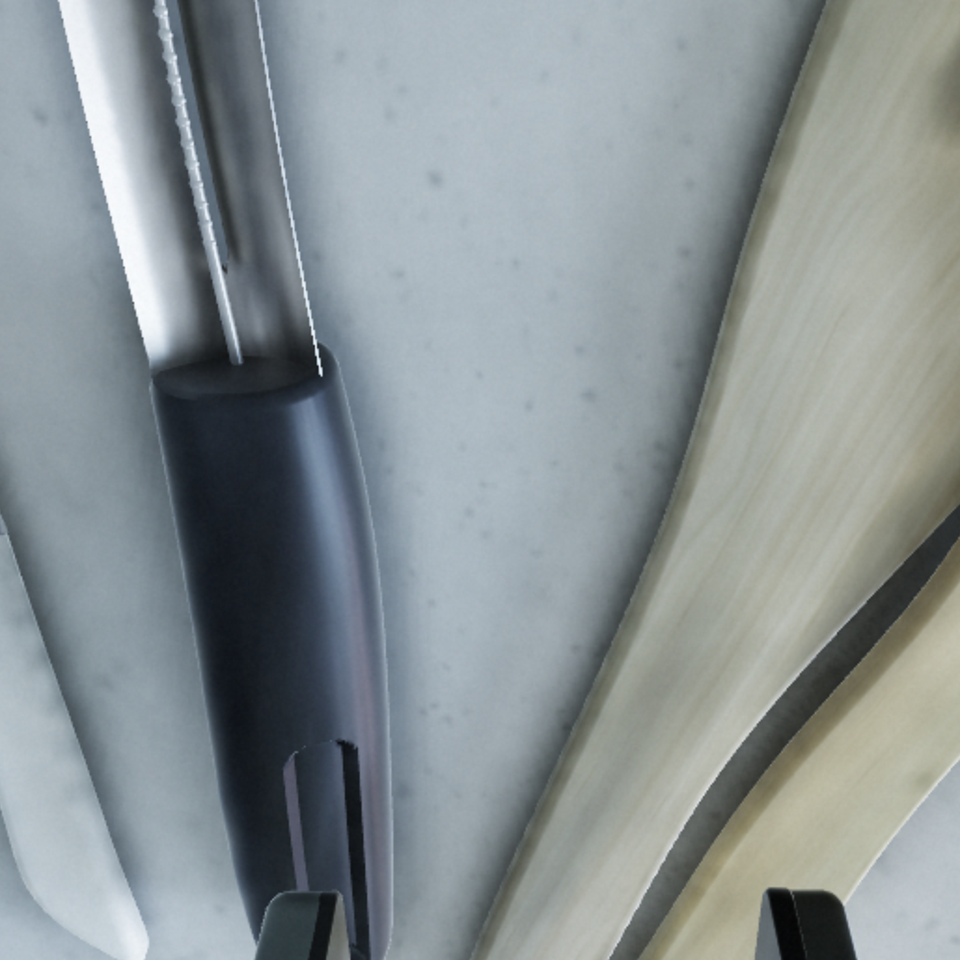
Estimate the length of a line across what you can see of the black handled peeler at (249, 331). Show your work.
Real size ≈ 2.1 cm
Endpoints: (145, 352), (311, 319)
Apparent size = √((311 - 145)² + (352 - 319)²) = 169 px
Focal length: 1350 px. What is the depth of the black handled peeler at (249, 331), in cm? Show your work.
Depth = focal length · real size / apparent size = 1350 · 2.1 / 169 = 16.8 cm
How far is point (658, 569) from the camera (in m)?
0.190
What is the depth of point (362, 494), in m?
0.178
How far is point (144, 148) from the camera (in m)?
0.154
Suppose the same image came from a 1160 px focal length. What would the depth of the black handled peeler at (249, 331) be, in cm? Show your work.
Depth = focal length · real size / apparent size = 1160 · 2.1 / 169 = 14.4 cm
